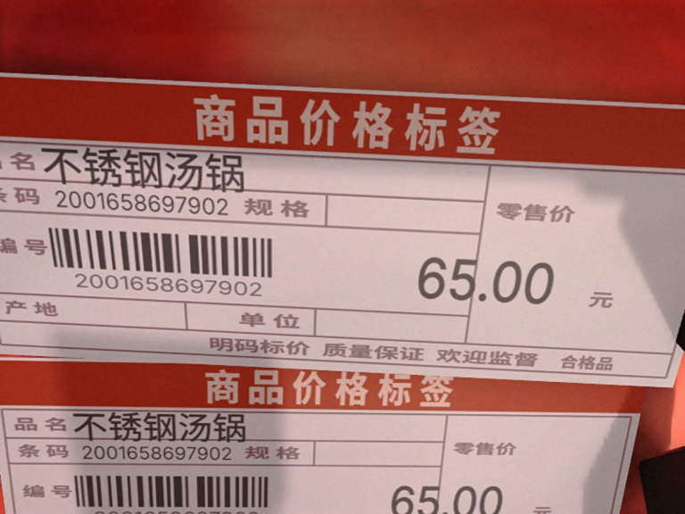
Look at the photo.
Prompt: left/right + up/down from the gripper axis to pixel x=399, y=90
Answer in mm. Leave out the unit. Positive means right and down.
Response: [8, -20]

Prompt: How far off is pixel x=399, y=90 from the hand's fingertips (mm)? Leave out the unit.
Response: 22

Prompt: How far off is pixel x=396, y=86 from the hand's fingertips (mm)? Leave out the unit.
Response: 23

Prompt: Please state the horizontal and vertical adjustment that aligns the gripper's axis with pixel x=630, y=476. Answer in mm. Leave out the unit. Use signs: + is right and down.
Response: [46, 40]

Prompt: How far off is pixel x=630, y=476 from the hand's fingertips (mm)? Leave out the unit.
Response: 62

